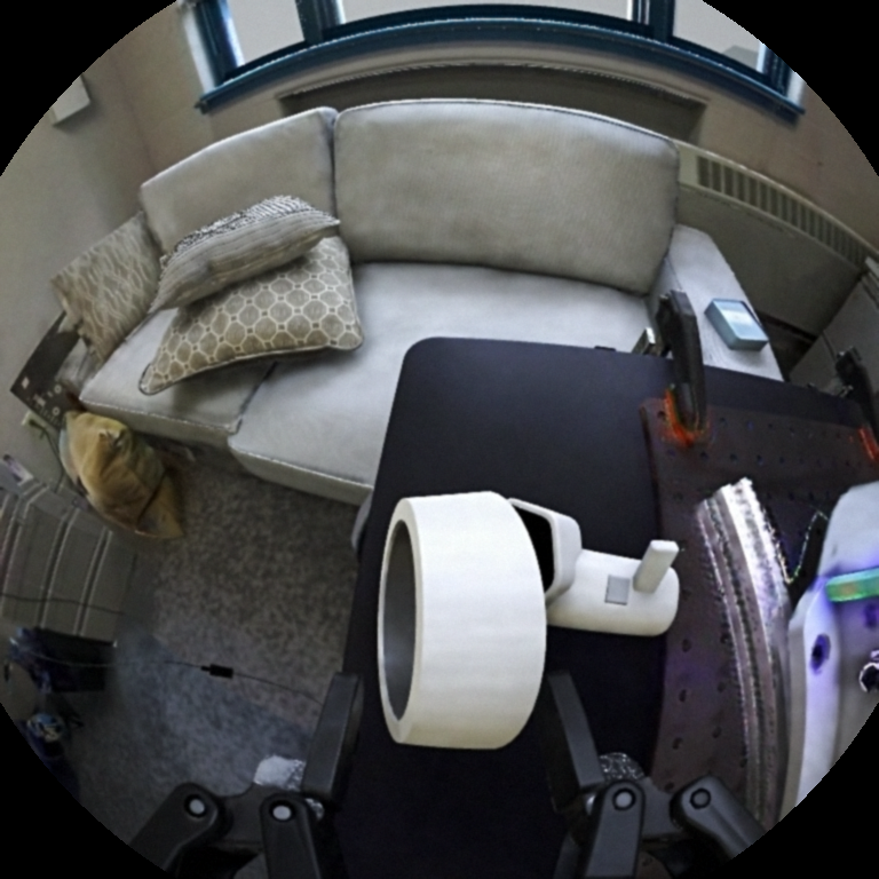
The black clamp at pixel x=687, y=398, left of the hand or right of it?
A) right
B) left
A) right
Looking at this frame, how far are the fingertips from the surface at x=544, y=571?
A) 21 cm
B) 5 cm
C) 8 cm
D) 13 cm
B) 5 cm
Would the hand remain short of the black clamp at pixel x=687, y=398 following a 20 cm forward move along its axis?
A) No
B) Yes
A) No
Specify the displacement of the fingertips to the surface at x=546, y=516, resolved along the gripper's left-right, up-down and forward-back axes.
A) 4 cm left, 3 cm down, 5 cm forward
B) 4 cm right, 3 cm up, 5 cm forward
C) 4 cm right, 3 cm down, 5 cm forward
D) 4 cm left, 3 cm up, 5 cm forward
B) 4 cm right, 3 cm up, 5 cm forward
How far would my fingertips travel in a straight line to get to the surface at x=749, y=654?
A) 10 cm
B) 15 cm
C) 6 cm
D) 25 cm
B) 15 cm
